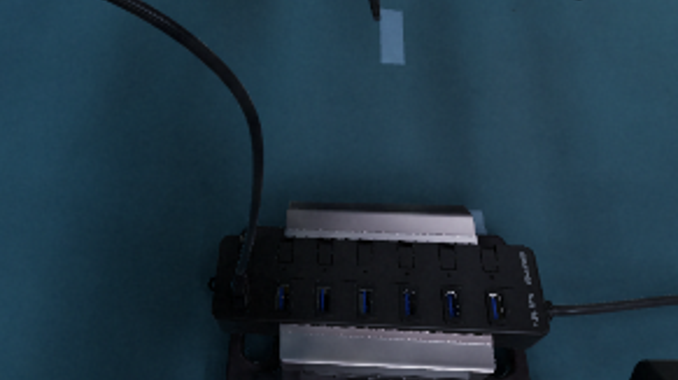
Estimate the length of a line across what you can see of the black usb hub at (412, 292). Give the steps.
Physical size ≈ 16.6 cm
Edge pixels: (207, 283), (542, 298)
Size in pixels = √((542 − 207)² + (298 − 283)²) = 335 px
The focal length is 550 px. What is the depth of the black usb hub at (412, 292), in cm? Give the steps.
Depth = focal length × physical size ÷ size in pixels = 550 × 16.6 ÷ 335 = 27.3 cm
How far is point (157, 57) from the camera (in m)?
0.446
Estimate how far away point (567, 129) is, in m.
0.387
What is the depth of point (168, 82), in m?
0.431
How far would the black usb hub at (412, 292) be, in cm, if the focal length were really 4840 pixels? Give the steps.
Depth = focal length × physical size ÷ size in pixels = 4840 × 16.6 ÷ 335 = 239.8 cm
